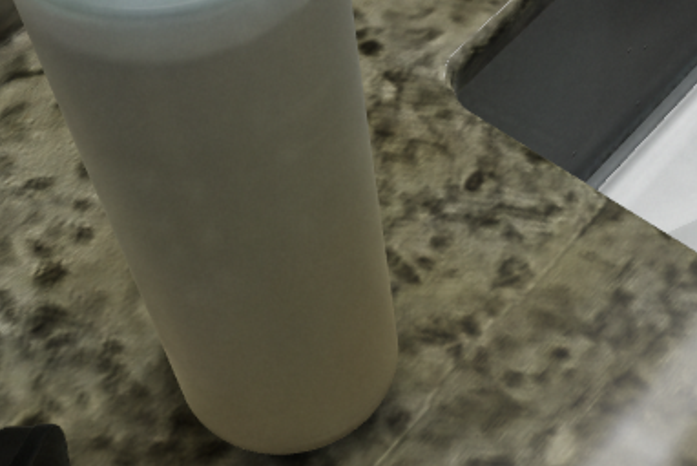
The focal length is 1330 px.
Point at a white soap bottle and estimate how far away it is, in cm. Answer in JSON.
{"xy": [247, 4], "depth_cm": 22.4}
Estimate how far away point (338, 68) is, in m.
0.259
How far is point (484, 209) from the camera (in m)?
0.410
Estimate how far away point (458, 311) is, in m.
0.389
